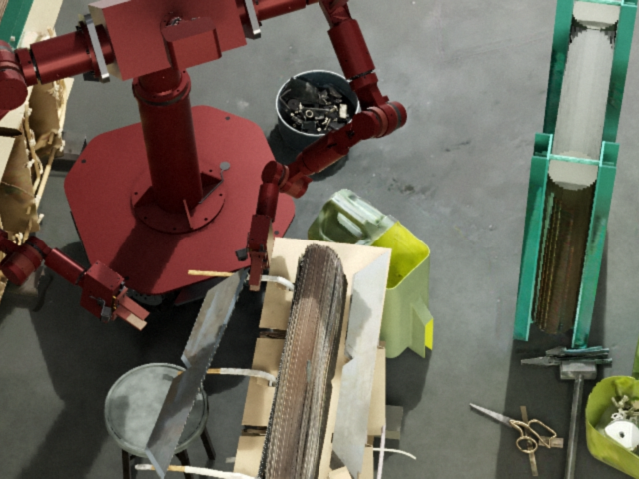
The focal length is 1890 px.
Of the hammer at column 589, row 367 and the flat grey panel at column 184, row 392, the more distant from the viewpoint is the hammer.
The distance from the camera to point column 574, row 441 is four hundred eighty-four centimetres.
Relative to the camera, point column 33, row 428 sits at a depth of four hundred ninety-four centimetres.
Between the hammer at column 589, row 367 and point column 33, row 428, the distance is one hundred forty-six centimetres.
